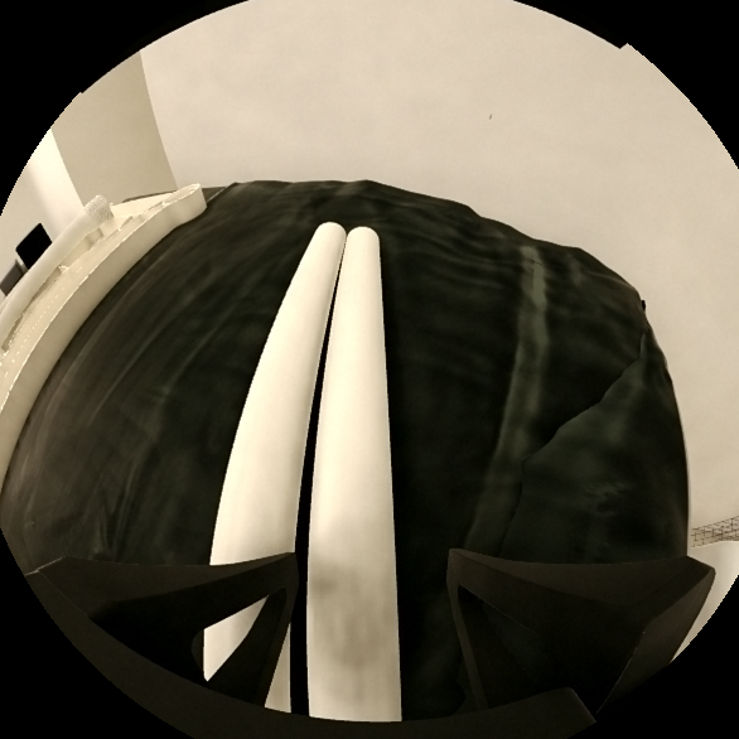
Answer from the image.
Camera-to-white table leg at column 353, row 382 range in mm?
Depth: 125 mm.
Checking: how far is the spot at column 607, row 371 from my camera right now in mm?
159 mm from the camera.
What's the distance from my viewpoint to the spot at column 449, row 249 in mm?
Close to 230 mm.
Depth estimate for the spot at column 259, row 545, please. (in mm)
86 mm or so.
